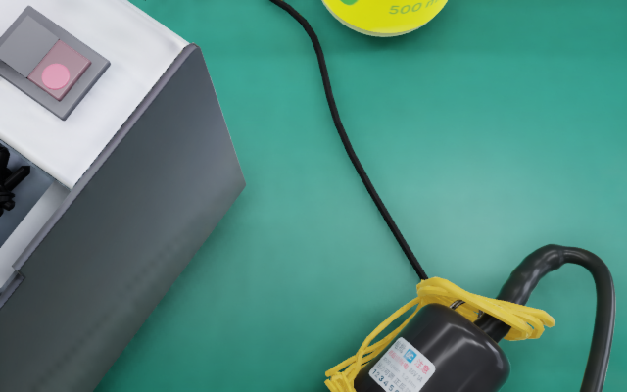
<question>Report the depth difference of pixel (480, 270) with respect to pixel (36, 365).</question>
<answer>roughly 11.2 cm</answer>
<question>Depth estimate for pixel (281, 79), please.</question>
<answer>roughly 31.1 cm</answer>
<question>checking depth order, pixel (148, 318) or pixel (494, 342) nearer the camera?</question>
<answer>pixel (494, 342)</answer>
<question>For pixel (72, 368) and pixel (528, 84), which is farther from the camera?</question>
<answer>pixel (528, 84)</answer>
